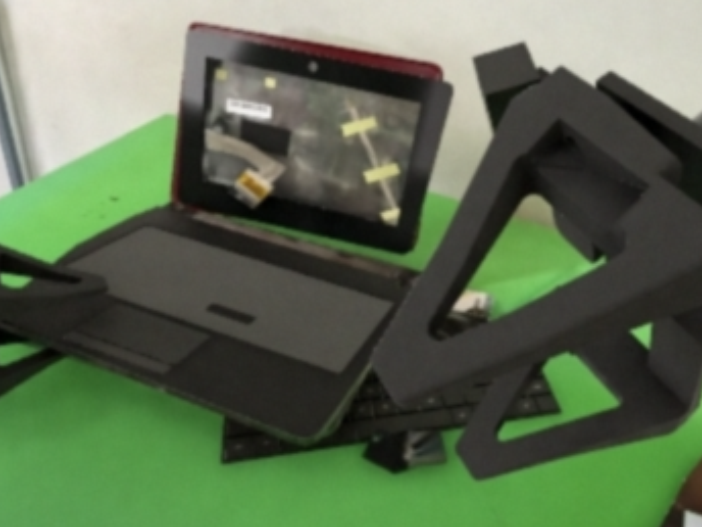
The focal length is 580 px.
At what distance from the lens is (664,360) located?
182mm

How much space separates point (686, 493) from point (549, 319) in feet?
1.20

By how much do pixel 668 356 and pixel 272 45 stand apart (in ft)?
1.43

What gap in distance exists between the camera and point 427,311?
0.445 ft

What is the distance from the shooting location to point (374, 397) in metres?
0.46

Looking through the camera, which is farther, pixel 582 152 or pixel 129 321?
pixel 129 321

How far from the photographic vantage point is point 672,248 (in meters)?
0.10

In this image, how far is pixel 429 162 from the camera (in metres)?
0.47

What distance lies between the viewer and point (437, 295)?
0.447 ft

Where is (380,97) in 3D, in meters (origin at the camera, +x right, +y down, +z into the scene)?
(0.026, -0.145, 0.500)

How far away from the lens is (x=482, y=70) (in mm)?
215

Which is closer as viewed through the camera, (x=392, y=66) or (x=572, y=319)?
(x=572, y=319)

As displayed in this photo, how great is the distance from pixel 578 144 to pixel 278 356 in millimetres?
327

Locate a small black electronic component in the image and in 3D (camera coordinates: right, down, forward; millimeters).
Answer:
(380,452), at (23, 130, 419)

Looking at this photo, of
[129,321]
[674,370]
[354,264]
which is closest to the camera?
[674,370]

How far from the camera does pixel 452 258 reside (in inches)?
5.44

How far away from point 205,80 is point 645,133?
0.50m

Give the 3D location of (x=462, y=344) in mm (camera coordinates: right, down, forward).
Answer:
(25, 18, 128)
